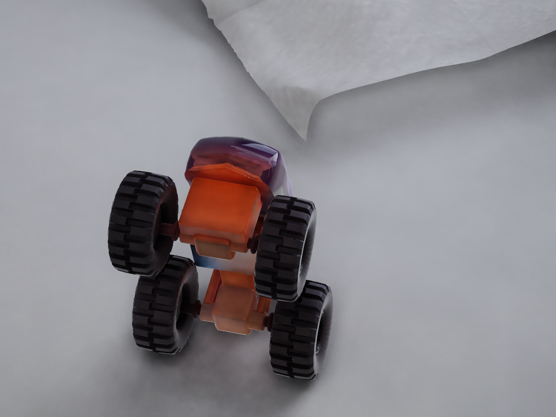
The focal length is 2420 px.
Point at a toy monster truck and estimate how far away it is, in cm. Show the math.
Location: (238, 207)
Endpoints: (108, 227), (309, 265)
Size in pixels = sqrt((309 - 108)^2 + (265 - 227)^2) = 205 px
Real size ≈ 5.5 cm
Distance = focal length * real size / size in pixels = 2420 * 5.5 / 205 = 64.9 cm
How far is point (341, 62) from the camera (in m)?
0.762
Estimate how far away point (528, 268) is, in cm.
70.9
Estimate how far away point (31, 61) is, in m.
0.802
